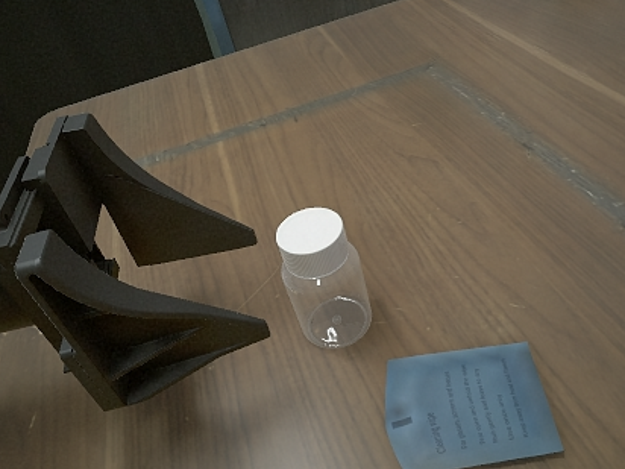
Q1. What's the camera's distance to pixel [87, 266]?
A1. The photo places pixel [87, 266] at a depth of 21.9cm.

Q2. Compare pixel [214, 26] with pixel [132, 298]: which one is closer to the camera?
A2. The nearer to the camera, of pixel [214, 26] and pixel [132, 298], is pixel [132, 298].

Q3. Can you tell how far the clear medicine bottle located at [343, 313] is from the camera?
A3. The camera sees the clear medicine bottle located at [343, 313] at a depth of 28.9cm.

Q4. What's the distance to the blue flat rectangle located at [492, 410] from the camera position?
A4. The depth of the blue flat rectangle located at [492, 410] is 25.7cm.

Q5. how far the clear medicine bottle located at [343, 313] from pixel [241, 387]
A5. Measured in 3D, the distance from the clear medicine bottle located at [343, 313] to pixel [241, 387] is 7.8cm.

Q6. Compute the depth of pixel [292, 76] in camera coordinates.
A6. The camera depth at pixel [292, 76] is 61.1cm.

Q7. How far does pixel [292, 76] sit from the blue flat rectangle located at [492, 410]?
A7. From the blue flat rectangle located at [492, 410] to pixel [292, 76] it is 46.4cm.

Q8. Is pixel [433, 418] or is pixel [401, 211] the farther one from the camera?
A8. Comparing pixel [401, 211] and pixel [433, 418], the more distant object is pixel [401, 211].

